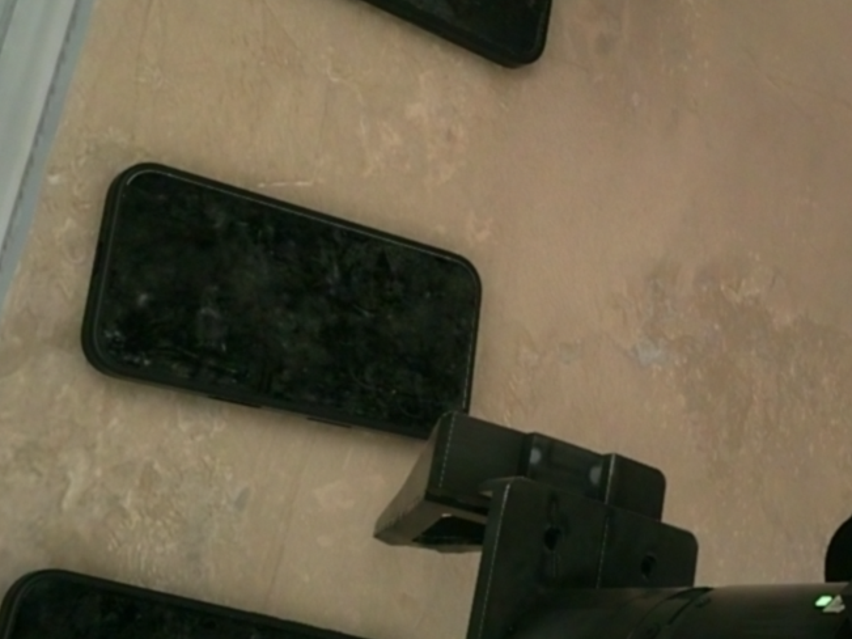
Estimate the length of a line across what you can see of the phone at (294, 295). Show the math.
Actual span ≈ 7.0 cm
Edges: (272, 399), (312, 217)
Span in the image = sqrt((312 - 272)^2 + (399 - 217)^2) = 186 px
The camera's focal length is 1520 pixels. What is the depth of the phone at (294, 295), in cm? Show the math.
Depth = focal length * actual span / span in the image = 1520 * 7.0 / 186 = 57.2 cm
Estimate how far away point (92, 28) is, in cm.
53.6
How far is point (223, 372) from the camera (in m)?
0.532
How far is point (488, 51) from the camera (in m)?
0.634
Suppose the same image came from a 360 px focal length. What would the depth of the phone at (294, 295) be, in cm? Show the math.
Depth = focal length * actual span / span in the image = 360 * 7.0 / 186 = 13.5 cm
